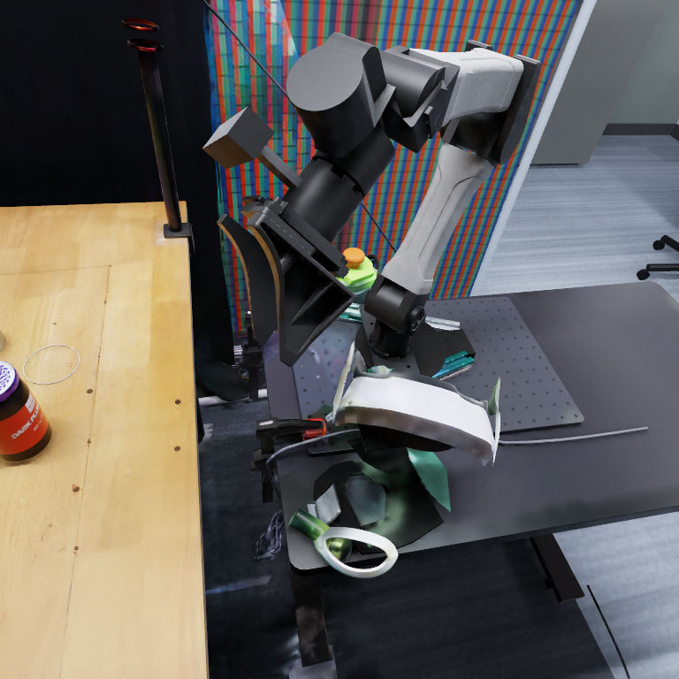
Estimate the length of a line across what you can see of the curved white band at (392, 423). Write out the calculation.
Actual size ~ 18.1 cm
Opposite edges: (332, 408), (496, 449)
Apparent size = sqrt((496 - 332)**2 + (449 - 408)**2) = 169 px
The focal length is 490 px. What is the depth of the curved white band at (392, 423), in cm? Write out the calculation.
Depth = focal length * actual size / apparent size = 490 * 18.1 / 169 = 52.5 cm
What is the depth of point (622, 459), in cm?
76.8
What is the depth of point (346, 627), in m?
1.321
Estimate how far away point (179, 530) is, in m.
0.611
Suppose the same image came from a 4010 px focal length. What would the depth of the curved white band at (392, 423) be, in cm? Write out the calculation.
Depth = focal length * actual size / apparent size = 4010 * 18.1 / 169 = 429.5 cm
